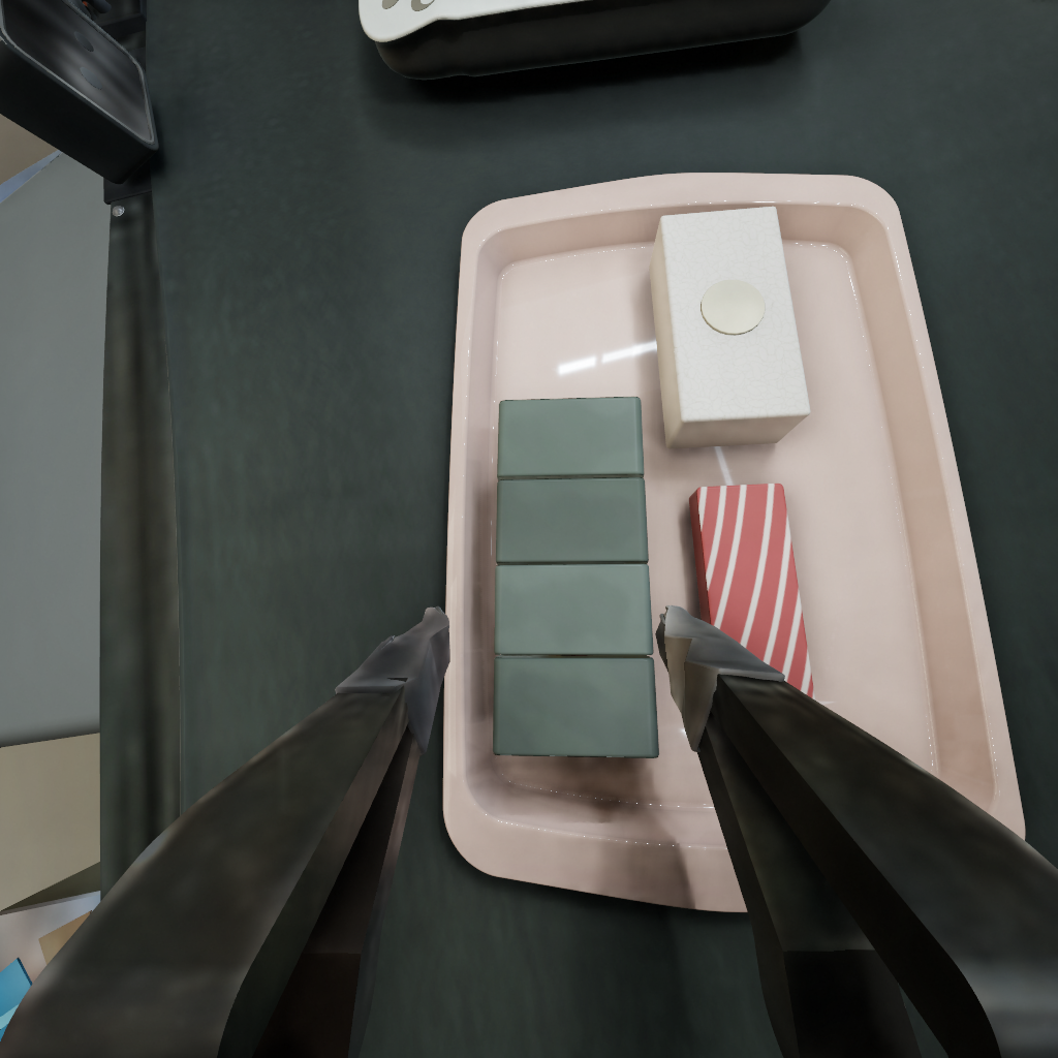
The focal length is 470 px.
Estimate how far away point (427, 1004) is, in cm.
12.9
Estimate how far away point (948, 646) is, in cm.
13.1
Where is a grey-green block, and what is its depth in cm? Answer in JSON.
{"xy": [617, 504], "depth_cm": 11.4}
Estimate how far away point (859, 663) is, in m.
0.137
